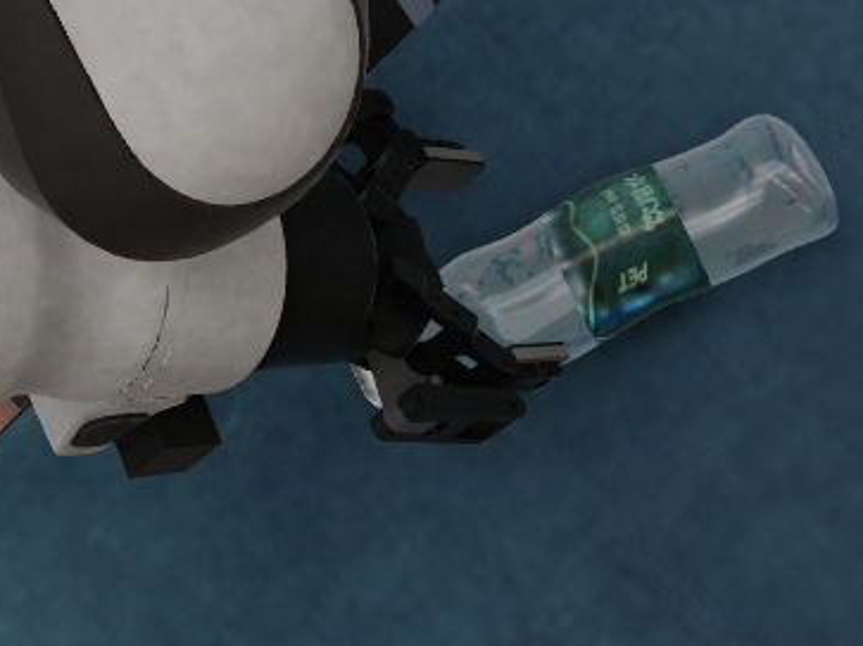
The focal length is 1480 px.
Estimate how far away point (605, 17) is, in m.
0.719
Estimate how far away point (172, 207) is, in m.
0.332
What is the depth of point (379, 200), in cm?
55.3
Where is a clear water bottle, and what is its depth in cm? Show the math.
Position in the image: (643, 245)
Edges: (608, 178), (669, 303)
Size in pixels = sqrt((669 - 608)**2 + (303 - 178)**2) = 139 px
Real size ~ 6.2 cm
Depth = focal length * real size / size in pixels = 1480 * 6.2 / 139 = 66.0 cm
